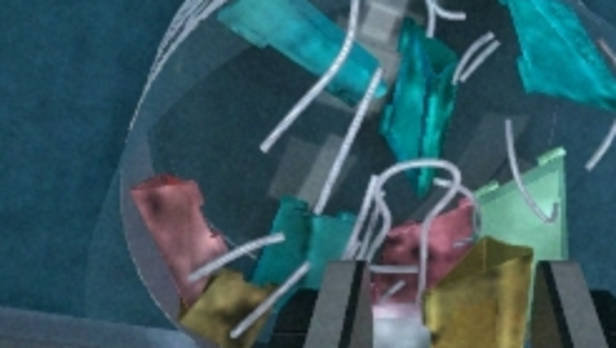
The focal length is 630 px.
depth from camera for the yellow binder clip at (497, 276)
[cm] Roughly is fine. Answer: 12 centimeters
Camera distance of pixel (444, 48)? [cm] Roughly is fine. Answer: 13 centimeters
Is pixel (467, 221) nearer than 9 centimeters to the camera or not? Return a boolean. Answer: false
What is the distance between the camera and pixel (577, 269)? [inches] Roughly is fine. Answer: 4 inches
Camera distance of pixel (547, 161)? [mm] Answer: 140 millimeters
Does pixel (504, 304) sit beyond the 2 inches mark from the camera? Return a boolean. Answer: true
